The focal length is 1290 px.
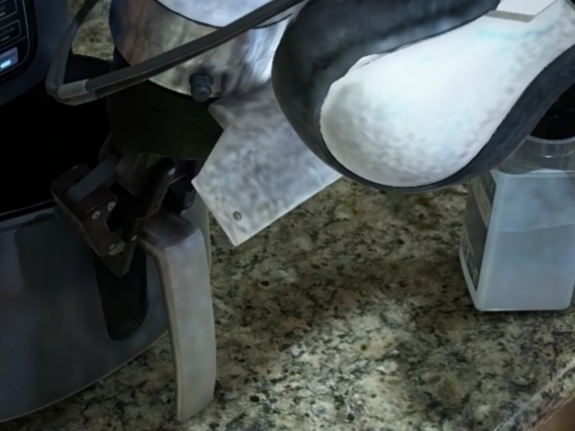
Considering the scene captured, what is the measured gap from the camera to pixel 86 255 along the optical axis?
2.480 feet

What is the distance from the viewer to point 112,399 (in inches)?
34.00

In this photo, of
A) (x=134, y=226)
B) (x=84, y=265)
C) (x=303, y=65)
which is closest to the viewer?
(x=303, y=65)

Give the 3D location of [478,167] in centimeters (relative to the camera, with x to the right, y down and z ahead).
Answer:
(7.3, -1.8, 49.6)

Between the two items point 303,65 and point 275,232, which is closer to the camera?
point 303,65

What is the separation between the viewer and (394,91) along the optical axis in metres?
0.468

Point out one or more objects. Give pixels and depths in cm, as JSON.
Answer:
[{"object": "translucent container", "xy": [511, 250], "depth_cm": 91.6}]

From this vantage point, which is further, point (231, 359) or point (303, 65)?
point (231, 359)

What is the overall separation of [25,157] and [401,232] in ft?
0.986

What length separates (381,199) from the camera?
1057 millimetres

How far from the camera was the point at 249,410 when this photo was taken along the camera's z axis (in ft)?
2.830

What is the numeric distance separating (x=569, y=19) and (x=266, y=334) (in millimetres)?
511

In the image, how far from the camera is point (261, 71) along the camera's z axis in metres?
0.610

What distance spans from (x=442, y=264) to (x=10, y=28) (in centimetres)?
38.1

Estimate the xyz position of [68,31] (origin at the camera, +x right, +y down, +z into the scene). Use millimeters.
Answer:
(-106, -89, 620)

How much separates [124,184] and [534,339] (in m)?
0.383

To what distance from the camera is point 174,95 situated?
617 millimetres

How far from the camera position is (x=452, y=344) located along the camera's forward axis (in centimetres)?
92.5
